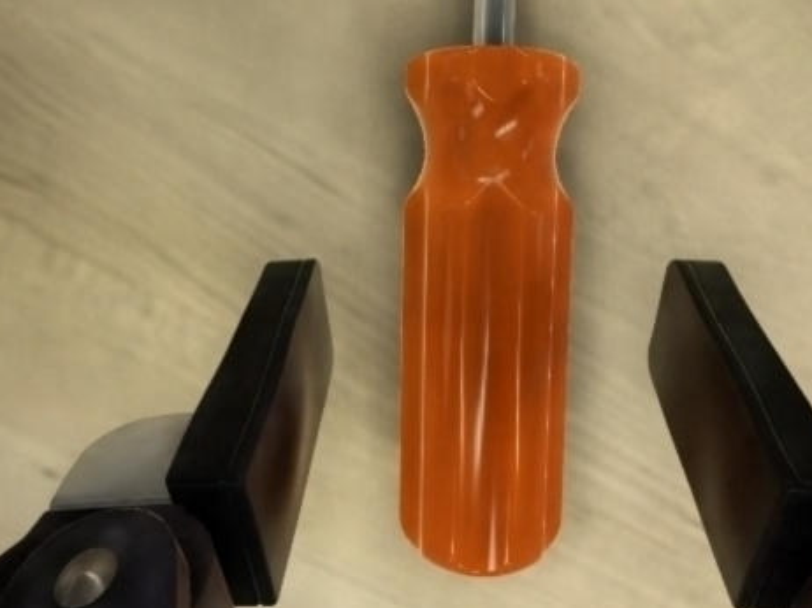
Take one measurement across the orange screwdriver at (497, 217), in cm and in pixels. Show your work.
Physical size ≈ 2.9 cm
Edges: (404, 215), (572, 219)
Size in pixels = √((572 - 404)² + (219 - 215)²) = 168 px
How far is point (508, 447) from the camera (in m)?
0.092
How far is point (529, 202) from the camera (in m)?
0.090
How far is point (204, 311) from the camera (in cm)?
12.3
